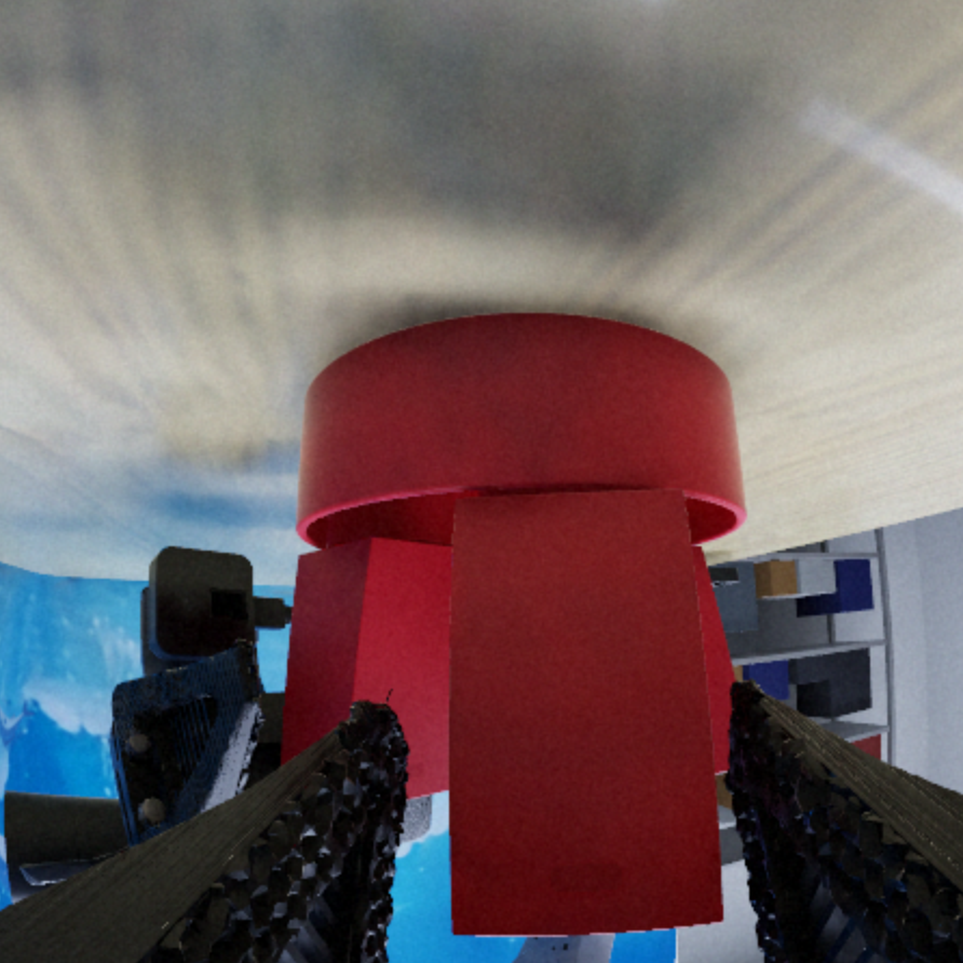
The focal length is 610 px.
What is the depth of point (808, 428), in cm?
15.7
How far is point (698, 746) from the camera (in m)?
0.075
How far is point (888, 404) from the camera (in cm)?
13.8
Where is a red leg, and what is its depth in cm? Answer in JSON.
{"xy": [605, 776], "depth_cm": 7.3}
